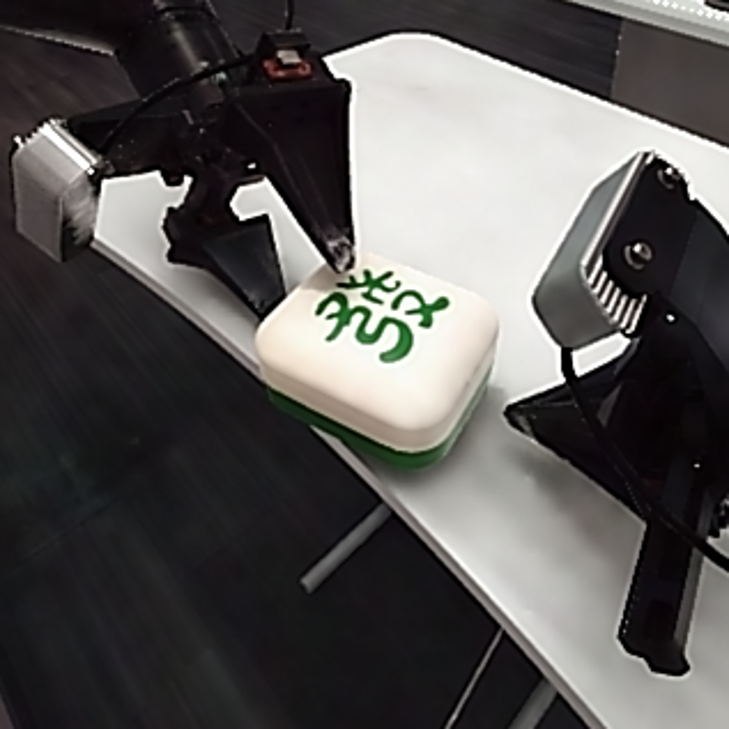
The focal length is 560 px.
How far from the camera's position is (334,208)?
25.8 centimetres

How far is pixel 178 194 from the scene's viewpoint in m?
0.437

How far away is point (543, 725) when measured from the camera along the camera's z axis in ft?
2.534

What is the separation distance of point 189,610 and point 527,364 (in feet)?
2.528

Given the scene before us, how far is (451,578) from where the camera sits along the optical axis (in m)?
0.898

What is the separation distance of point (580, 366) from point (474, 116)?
1.001ft

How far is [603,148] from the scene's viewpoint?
44.7 cm

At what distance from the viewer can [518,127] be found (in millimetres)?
476

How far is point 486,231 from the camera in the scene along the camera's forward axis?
1.267 feet

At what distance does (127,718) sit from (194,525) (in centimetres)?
25.6

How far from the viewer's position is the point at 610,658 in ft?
0.722

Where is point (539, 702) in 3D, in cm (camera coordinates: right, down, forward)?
(25.6, 42.9, 76.7)

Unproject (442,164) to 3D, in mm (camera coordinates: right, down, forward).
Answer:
(78, -176, 444)

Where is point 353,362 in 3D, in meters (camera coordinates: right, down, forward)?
(0.003, -0.006, 0.244)

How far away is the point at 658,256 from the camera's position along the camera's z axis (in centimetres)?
14.3
